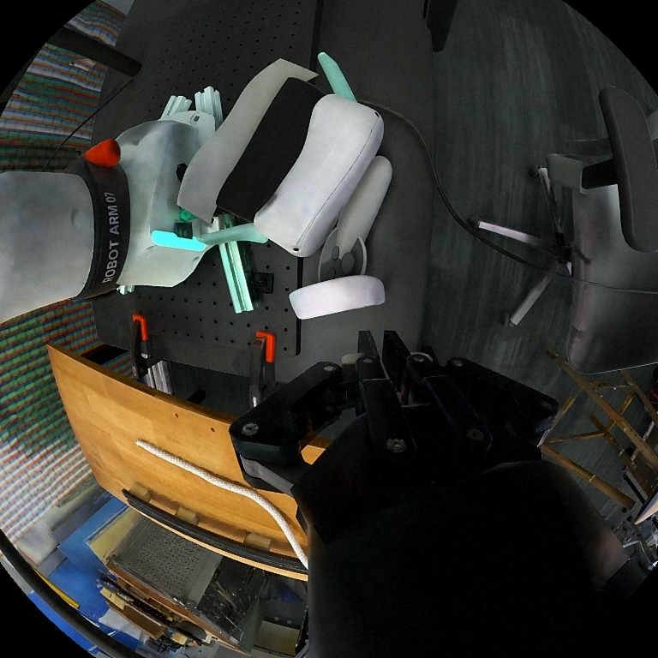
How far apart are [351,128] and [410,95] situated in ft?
0.50

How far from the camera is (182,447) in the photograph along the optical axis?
0.47 metres

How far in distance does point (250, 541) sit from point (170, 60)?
964 mm

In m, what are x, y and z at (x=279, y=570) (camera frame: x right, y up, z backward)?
(-0.143, -0.699, -0.583)

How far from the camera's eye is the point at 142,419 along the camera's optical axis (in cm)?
47.4

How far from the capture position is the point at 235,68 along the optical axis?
0.24m

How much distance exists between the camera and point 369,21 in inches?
8.09

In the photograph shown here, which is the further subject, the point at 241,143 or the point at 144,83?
the point at 144,83

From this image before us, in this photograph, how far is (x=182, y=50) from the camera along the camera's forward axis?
232 mm

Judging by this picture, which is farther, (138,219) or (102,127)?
(102,127)

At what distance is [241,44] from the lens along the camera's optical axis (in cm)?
22.6

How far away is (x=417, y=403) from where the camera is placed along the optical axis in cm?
11.0

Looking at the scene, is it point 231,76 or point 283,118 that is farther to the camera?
point 231,76

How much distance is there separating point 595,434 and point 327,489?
146.7 cm

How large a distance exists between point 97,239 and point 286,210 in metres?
0.15

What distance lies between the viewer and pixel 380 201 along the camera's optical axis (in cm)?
26.1

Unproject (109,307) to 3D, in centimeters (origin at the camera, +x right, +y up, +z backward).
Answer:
(-41.0, 4.1, -40.5)
